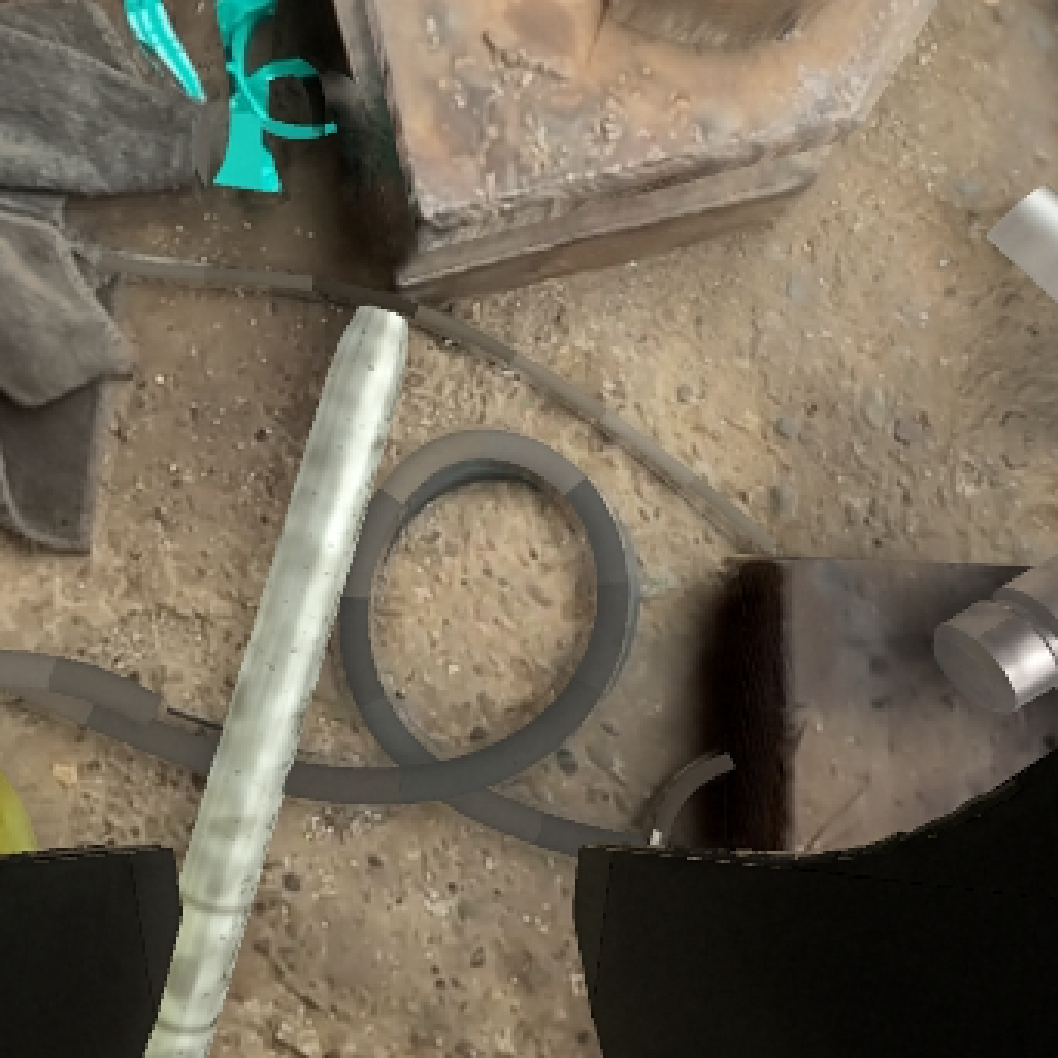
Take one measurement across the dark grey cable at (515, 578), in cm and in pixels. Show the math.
Actual span ≈ 16.7 cm
Edges: (465, 816), (544, 442)
Span in pixels = sqrt((544 - 465)^2 + (816 - 442)^2) = 382 px
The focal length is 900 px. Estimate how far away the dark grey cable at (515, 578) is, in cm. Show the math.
Depth = focal length * actual span / span in pixels = 900 * 16.7 / 382 = 39.3 cm
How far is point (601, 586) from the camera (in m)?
0.40
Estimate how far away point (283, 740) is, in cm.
37.9
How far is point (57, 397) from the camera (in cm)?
38.8
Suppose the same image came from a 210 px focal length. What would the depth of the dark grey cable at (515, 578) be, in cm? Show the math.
Depth = focal length * actual span / span in pixels = 210 * 16.7 / 382 = 9.2 cm
